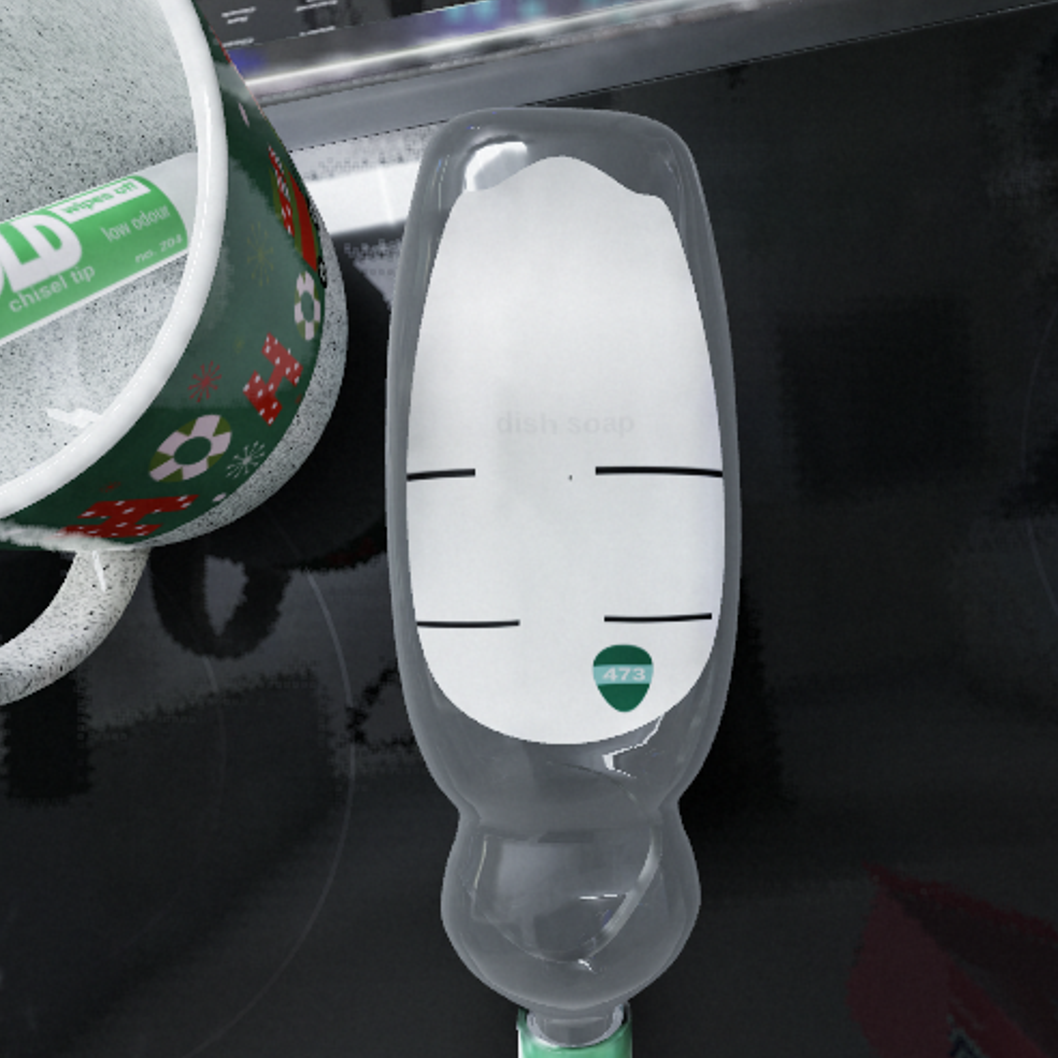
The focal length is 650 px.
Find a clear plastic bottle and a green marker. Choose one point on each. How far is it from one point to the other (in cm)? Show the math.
Clear plastic bottle: at (506, 467), depth ~ 14.0 cm
Green marker: at (56, 244), depth ~ 13.5 cm
Gap across the image ~ 10.3 cm
Depth gap = 14.0 - 13.5 = 0.5 cm
Straight-line distance = sqrt(gap across the image**2 + depth gap**2) = sqrt(10.3**2 + 0.5**2) = 10.3 cm
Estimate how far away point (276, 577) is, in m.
0.195
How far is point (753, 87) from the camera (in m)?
0.190
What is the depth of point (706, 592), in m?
0.151
